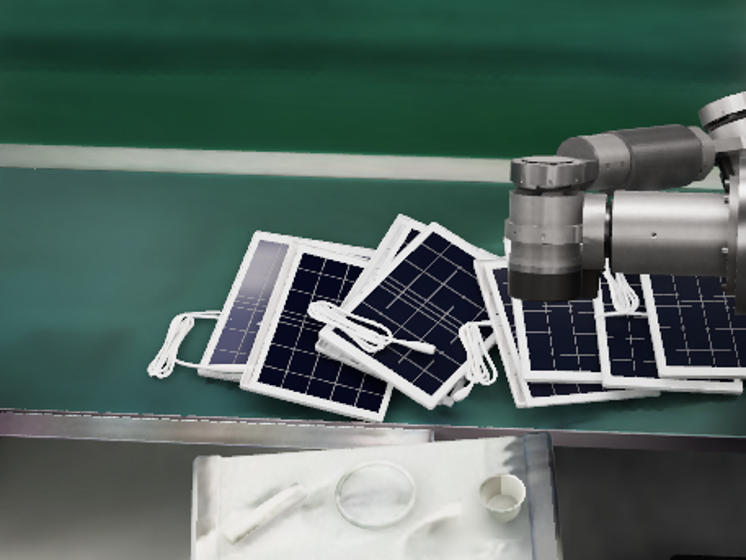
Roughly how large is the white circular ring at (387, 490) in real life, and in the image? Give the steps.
Physical size ≈ 8.4 cm
Opposite edges: (335, 494), (417, 494)
Apparent size = 417 − 335 = 82 px
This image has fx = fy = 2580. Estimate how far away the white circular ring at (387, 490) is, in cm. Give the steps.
Depth = focal length × physical size ÷ apparent size = 2580 × 8.4 ÷ 82 = 264.3 cm
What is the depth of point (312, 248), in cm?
304.1
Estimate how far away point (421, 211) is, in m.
3.124
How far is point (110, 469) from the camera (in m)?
2.892
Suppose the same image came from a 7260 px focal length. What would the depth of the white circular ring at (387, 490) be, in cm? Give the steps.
Depth = focal length × physical size ÷ apparent size = 7260 × 8.4 ÷ 82 = 743.7 cm
